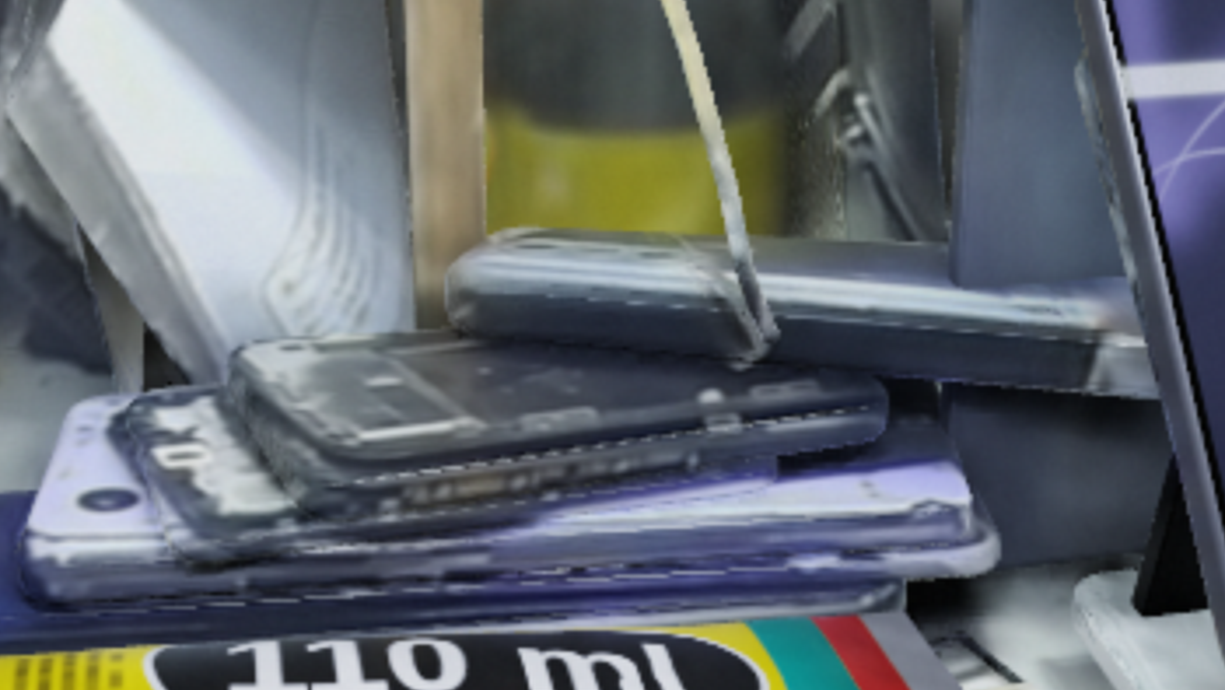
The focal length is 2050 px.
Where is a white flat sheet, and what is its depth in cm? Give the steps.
Location: (145, 120)
Opposite edges: (14, 124), (394, 83)
Apparent size = sqrt((394 - 14)^2 + (124 - 83)^2) = 382 px
Actual size: about 6.7 cm
Depth = focal length * actual size / apparent size = 2050 * 6.7 / 382 = 36.0 cm
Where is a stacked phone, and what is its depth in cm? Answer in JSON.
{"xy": [85, 534], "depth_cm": 33.7}
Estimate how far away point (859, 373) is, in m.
0.364
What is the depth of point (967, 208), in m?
0.366
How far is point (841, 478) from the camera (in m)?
0.357
